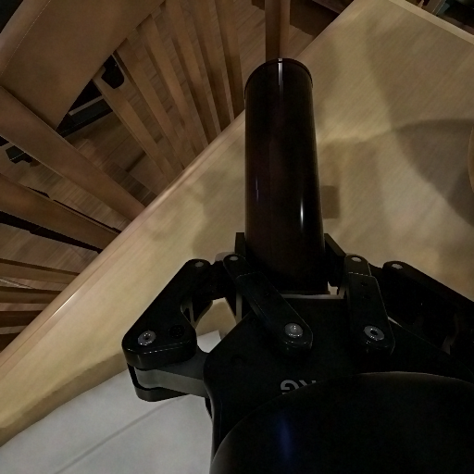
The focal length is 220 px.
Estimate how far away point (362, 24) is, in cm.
31.7
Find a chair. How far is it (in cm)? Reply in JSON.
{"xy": [78, 44], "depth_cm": 22.2}
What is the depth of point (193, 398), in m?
0.174
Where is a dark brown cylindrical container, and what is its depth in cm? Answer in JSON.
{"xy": [276, 88], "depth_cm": 15.6}
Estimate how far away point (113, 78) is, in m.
0.262
